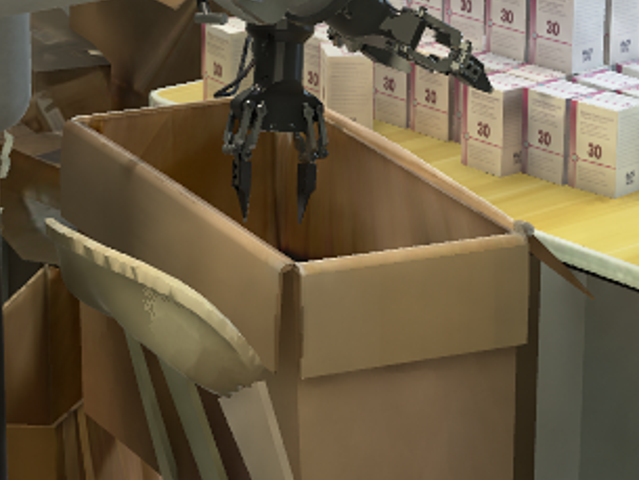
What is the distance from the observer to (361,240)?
3.04 m

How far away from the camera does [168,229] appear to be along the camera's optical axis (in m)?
2.86

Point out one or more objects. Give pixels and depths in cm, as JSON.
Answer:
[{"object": "medicine box", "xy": [499, 40], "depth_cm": 321.6}]

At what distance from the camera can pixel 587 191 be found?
10.094 feet

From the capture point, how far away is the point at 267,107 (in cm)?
293.6

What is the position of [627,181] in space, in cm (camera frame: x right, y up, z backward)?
(31.6, 6.0, -306.3)

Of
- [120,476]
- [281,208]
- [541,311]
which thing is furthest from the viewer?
[541,311]

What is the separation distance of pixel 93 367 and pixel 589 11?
0.64m

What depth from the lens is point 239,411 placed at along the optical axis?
104.50 inches

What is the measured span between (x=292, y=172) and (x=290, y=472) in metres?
0.57

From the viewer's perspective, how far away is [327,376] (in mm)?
2696

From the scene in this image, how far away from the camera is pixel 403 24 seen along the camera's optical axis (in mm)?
2324

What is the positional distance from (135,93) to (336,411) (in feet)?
5.28

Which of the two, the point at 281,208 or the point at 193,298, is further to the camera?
the point at 281,208

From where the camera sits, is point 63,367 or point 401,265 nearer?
point 401,265

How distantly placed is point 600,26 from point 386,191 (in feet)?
1.15

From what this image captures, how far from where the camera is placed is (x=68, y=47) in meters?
4.36

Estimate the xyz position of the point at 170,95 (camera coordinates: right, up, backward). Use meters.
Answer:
(-0.169, 0.164, -3.405)
